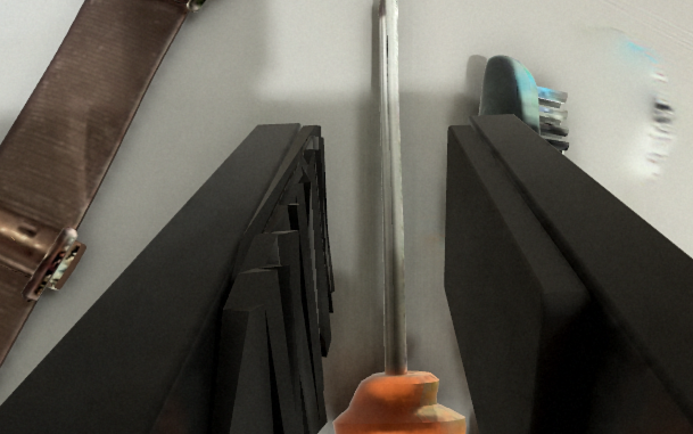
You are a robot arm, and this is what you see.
From where the picture was taken, the orange screwdriver seen at <417, 414> is about 8.1 centimetres away.
In this image, the depth of point <85, 117> is roughly 10.6 centimetres.
The distance from the camera to point <357, 408> is 8.5 centimetres.
